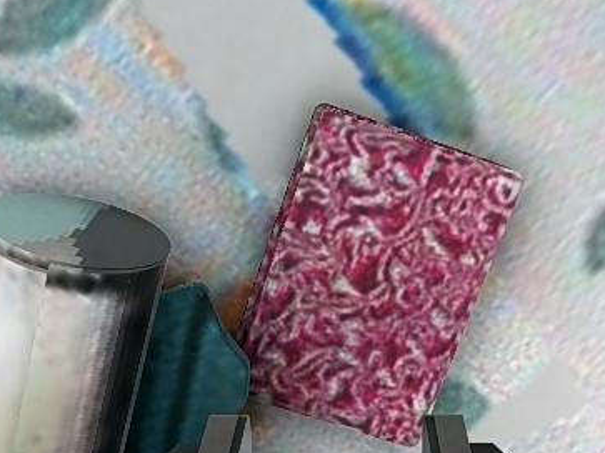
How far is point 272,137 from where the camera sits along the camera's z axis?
1.035ft

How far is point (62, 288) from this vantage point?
0.28m

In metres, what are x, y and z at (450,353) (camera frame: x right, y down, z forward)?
(0.042, 0.036, 0.322)

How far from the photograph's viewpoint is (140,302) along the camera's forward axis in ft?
0.96

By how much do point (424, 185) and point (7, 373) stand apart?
117mm

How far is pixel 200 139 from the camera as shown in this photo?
317mm

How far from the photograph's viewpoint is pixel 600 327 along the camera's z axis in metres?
0.33

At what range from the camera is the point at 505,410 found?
1.106 ft

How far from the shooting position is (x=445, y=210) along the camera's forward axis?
30.9cm

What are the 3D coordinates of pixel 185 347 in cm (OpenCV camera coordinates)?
(-3.1, 3.2, 31.1)

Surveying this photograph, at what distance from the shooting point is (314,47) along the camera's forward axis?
0.31 m

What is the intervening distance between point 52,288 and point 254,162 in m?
0.07

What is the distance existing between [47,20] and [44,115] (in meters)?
0.03

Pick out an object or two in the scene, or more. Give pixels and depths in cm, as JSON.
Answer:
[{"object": "pink patterned playing card", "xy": [369, 352], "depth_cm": 32.4}]

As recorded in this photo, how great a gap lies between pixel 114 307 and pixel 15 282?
0.079ft
